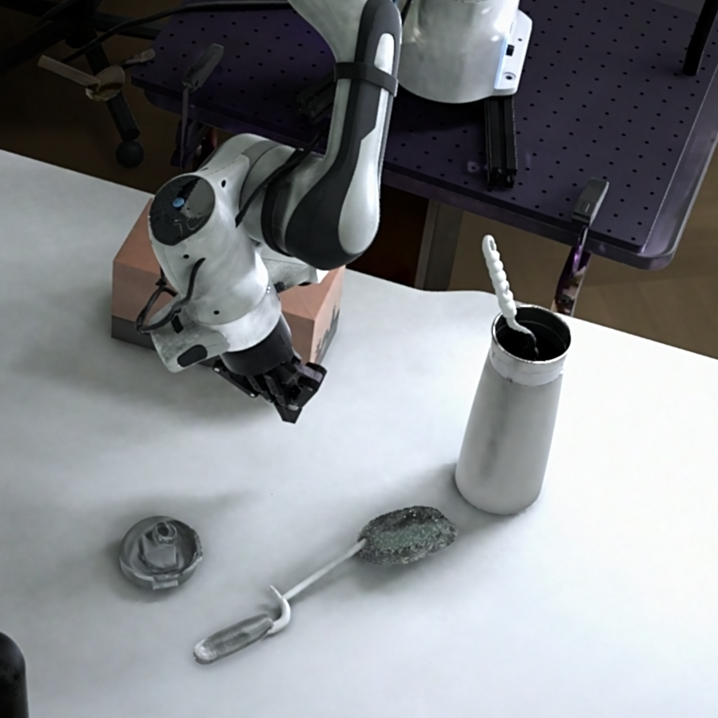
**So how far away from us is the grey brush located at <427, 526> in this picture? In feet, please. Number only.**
7.2

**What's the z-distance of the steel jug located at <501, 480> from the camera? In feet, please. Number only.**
7.4

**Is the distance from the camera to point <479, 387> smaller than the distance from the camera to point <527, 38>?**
Yep.

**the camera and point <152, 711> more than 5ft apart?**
Yep.

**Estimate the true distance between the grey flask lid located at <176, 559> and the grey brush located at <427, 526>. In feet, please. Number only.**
0.9

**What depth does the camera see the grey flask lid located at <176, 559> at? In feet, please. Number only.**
7.1

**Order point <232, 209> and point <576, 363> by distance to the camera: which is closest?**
point <232, 209>

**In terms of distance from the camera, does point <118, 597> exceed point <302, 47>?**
Nope.

